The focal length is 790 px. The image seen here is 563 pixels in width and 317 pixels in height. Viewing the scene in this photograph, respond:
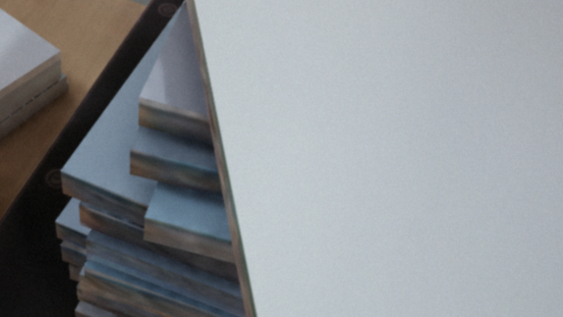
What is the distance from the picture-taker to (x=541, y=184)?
0.689 feet

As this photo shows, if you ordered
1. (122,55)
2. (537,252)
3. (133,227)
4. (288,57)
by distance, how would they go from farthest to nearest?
(122,55)
(133,227)
(288,57)
(537,252)

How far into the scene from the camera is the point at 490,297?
0.185 meters

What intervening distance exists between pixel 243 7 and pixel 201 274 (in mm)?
89

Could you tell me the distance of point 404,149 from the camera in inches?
8.28

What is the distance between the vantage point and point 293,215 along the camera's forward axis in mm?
191

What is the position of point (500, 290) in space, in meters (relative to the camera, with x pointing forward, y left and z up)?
(0.187, -0.052, -0.031)

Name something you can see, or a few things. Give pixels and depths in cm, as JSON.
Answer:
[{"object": "particleboard panel", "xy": [187, 287], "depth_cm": 26.5}]

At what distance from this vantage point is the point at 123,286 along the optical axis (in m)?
0.272

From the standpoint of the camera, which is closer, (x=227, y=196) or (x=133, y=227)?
(x=227, y=196)

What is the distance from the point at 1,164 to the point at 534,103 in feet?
2.439

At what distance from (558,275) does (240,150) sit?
84mm

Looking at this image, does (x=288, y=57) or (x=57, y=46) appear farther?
(x=57, y=46)

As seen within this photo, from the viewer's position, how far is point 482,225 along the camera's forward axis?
19.8 cm

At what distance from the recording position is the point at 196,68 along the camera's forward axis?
235 mm

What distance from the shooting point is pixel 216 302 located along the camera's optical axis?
26.6cm

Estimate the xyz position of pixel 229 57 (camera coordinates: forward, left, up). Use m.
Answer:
(0.222, 0.015, 0.028)

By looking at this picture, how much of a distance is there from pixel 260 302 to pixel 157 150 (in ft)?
0.235
